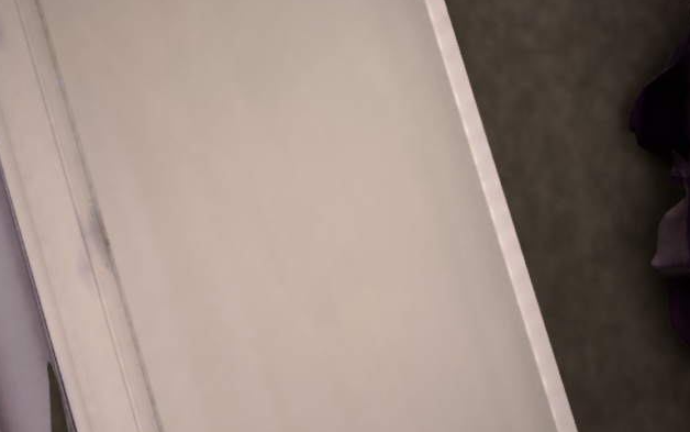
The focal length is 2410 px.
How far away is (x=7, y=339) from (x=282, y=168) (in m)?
0.082

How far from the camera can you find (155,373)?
531mm

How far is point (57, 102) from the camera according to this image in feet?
1.787

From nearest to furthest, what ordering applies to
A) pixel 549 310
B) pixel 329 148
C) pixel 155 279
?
pixel 329 148 → pixel 155 279 → pixel 549 310

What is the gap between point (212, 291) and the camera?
0.518 metres

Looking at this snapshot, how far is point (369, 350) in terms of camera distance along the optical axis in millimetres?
492

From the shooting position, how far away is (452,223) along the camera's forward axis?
0.477m

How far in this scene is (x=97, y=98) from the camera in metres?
0.535

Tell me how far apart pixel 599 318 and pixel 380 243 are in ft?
0.330

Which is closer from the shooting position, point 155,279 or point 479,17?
point 155,279

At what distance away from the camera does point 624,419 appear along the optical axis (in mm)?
567

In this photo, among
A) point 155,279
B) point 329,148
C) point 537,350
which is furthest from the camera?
point 155,279

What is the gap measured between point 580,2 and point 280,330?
0.430 feet

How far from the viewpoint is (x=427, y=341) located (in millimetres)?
483

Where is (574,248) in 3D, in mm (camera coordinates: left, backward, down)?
(-55, -574, 8)

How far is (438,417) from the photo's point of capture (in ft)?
1.583

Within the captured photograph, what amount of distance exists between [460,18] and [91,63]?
9.2 centimetres

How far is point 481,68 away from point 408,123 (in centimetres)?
9.2

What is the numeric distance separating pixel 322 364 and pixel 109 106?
80 millimetres

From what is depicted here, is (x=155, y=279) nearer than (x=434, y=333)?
No

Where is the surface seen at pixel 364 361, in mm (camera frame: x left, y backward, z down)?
(-4, -493, 30)

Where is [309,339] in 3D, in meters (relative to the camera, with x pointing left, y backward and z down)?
(0.007, -0.502, 0.026)

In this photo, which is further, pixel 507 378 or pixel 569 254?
pixel 569 254
